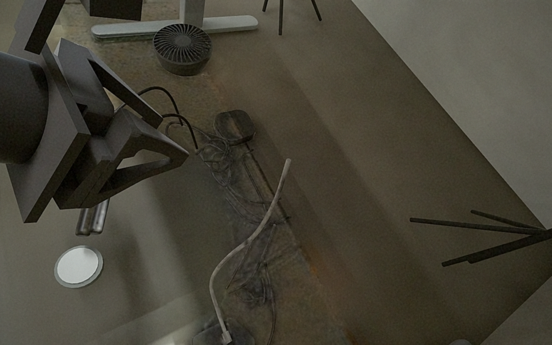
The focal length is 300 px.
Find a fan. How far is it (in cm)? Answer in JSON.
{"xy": [172, 41], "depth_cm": 107.2}
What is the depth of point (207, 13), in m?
1.345
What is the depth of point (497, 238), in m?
1.171
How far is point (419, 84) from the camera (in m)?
1.568
